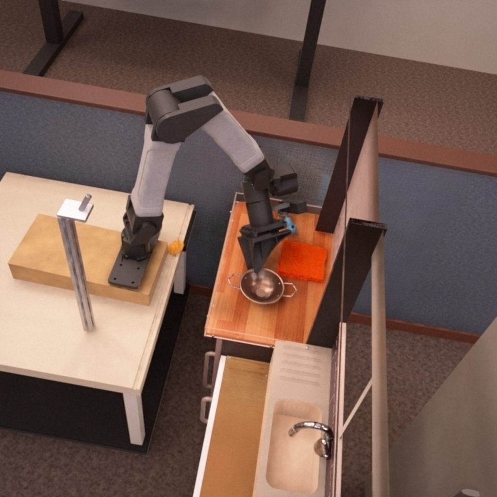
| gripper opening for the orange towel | 0.11m |
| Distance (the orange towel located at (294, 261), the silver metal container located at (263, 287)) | 0.11m |
